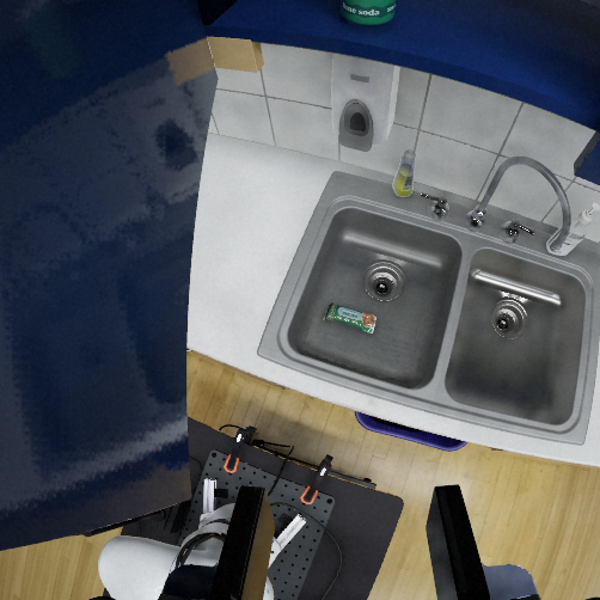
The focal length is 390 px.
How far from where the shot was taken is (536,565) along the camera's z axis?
49.83 inches

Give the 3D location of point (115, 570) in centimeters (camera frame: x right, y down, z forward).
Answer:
(-26.0, 36.7, 39.9)

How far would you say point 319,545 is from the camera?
0.758 m

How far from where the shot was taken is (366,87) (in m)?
0.659

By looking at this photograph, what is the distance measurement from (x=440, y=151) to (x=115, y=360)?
88.6 cm

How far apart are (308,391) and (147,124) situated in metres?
0.700

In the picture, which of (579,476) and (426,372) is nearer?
(426,372)

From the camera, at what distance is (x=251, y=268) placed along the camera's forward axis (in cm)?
96.6

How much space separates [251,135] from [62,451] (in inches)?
43.10

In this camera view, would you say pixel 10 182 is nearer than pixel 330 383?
Yes

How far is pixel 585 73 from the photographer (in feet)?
0.949

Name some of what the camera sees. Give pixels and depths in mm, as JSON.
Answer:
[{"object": "green soda can", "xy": [366, 7], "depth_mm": 301}, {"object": "wall-mounted dispenser", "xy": [357, 139], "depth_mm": 784}, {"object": "faucet spout", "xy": [503, 166], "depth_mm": 704}, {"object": "green snack packet", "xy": [360, 319], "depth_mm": 1000}]

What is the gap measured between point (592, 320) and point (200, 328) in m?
1.008

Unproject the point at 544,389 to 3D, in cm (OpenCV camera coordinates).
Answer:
(65.2, 25.9, 88.7)

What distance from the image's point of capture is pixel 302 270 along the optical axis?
3.116ft

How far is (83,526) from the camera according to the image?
0.139 meters

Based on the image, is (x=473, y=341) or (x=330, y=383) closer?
(x=330, y=383)

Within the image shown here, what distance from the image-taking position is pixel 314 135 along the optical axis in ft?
3.228
